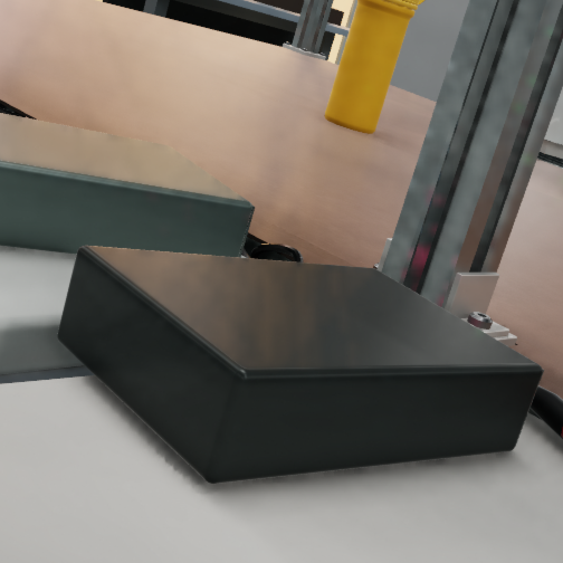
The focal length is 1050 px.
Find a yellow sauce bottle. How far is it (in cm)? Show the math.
Position in the image: (382, 34)
Opposite edges: (344, 127), (386, 1)
Apparent size = √((386 − 344)² + (127 − 1)²) = 133 px
Physical size ≈ 13.8 cm
Depth = focal length × physical size ÷ apparent size = 1050 × 13.8 ÷ 133 = 108.9 cm
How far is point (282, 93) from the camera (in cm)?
125.9
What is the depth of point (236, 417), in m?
0.291
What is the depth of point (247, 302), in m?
0.347
